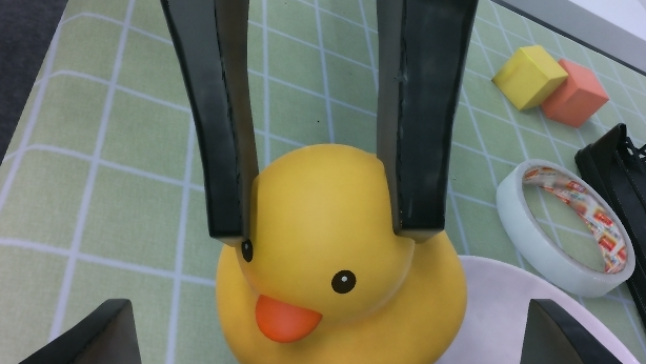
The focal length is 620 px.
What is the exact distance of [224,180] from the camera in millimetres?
81

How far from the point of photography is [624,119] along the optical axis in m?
0.570

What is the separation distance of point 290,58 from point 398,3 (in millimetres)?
294

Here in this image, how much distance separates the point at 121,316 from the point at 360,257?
0.148 ft

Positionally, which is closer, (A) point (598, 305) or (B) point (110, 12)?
(B) point (110, 12)

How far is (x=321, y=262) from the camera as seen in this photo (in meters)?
0.085

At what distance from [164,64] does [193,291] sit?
0.430 ft

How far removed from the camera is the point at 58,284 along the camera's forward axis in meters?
0.217

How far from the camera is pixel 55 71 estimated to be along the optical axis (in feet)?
0.934

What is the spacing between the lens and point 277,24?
1.284 feet

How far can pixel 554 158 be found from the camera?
0.456m

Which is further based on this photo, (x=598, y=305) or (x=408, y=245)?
(x=598, y=305)

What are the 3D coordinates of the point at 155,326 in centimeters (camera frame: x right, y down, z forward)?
(-6.1, 5.2, 22.5)

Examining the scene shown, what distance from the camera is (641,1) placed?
0.860 m

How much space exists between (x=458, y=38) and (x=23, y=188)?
0.203 metres

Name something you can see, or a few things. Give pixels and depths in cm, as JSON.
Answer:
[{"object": "yellow cube", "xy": [541, 71], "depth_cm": 45.7}]

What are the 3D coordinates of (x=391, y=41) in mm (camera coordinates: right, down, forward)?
(10, -21, 91)

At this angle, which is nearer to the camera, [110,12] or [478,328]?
[478,328]
